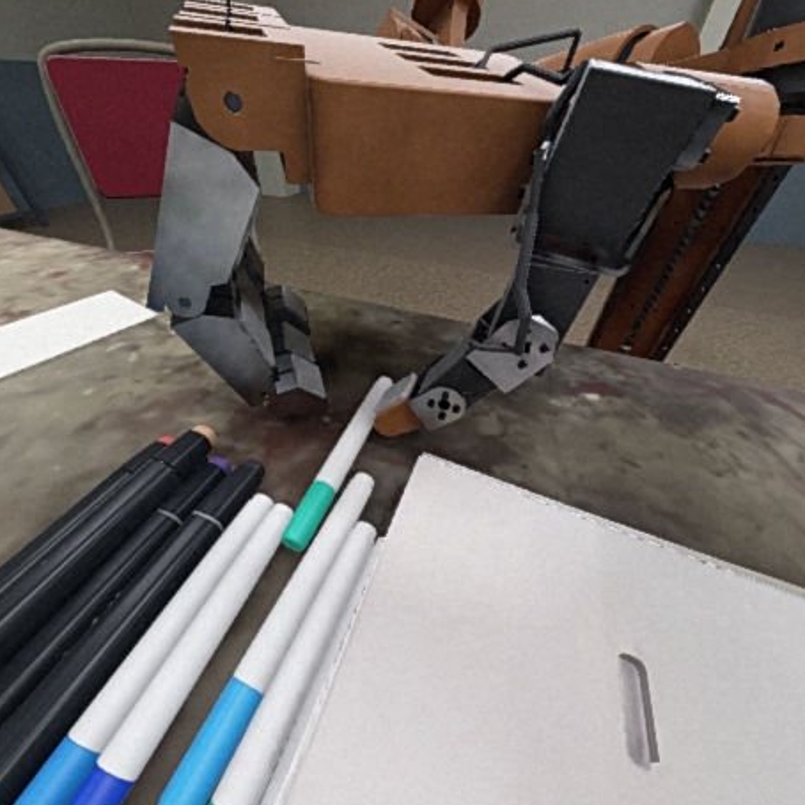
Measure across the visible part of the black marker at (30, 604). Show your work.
Real size ≈ 1.9 cm
Endpoints: (10, 582), (47, 623)
Apparent size = √((47 - 10)² + (623 - 582)²) = 55 px
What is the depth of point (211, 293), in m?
0.152
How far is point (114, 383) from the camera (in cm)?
24.8
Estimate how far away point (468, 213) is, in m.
0.133
